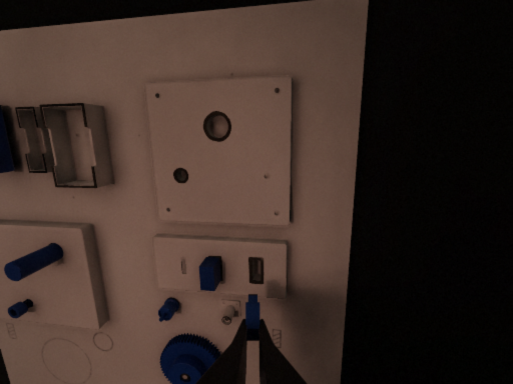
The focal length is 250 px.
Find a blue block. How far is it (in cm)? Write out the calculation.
Position in the image: (209, 265)
Endpoints: (209, 257), (209, 291)
Size in the image = 291 - 257 = 34 px
Actual size ~ 2.6 cm
Depth = focal length * actual size / size in the image = 250 * 2.6 / 34 = 19.1 cm
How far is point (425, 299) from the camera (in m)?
0.207
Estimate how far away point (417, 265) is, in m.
0.201
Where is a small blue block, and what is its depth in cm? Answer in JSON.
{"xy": [252, 316], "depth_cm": 16.1}
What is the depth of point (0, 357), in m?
0.306
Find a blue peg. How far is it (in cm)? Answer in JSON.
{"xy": [13, 270], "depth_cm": 19.5}
